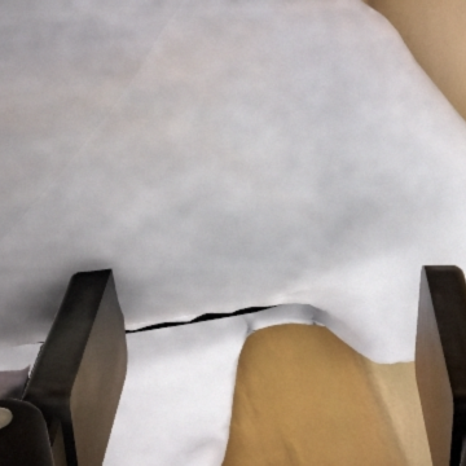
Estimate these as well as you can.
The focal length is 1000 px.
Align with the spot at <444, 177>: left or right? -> The answer is right.
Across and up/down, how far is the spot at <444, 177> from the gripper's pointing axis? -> Move the gripper 3.1 cm to the right and 1.6 cm up.
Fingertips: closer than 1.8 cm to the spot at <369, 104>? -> Nope.
